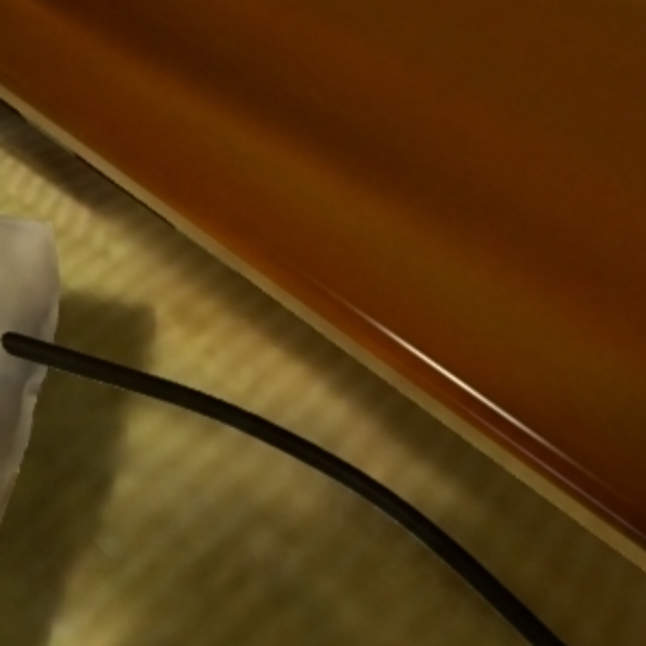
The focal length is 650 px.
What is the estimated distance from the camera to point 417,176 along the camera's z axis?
0.264 ft

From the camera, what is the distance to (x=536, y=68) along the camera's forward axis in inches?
3.29

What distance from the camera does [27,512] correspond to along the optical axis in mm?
166

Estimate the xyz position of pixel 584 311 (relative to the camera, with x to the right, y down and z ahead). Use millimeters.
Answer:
(26, -1, 76)

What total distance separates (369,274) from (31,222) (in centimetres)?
7.5

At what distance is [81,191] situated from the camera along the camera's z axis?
21.0 centimetres

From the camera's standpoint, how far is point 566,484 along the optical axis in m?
0.072

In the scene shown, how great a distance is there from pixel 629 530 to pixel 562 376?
16mm

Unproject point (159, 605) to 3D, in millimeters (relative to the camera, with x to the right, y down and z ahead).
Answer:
(-41, 69, 155)

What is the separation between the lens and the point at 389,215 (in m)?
0.079

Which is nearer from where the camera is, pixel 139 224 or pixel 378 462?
pixel 378 462

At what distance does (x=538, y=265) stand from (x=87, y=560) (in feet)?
0.436

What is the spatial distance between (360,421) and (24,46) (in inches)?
4.81

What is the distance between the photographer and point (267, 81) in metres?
0.085

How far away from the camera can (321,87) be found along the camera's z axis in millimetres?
84
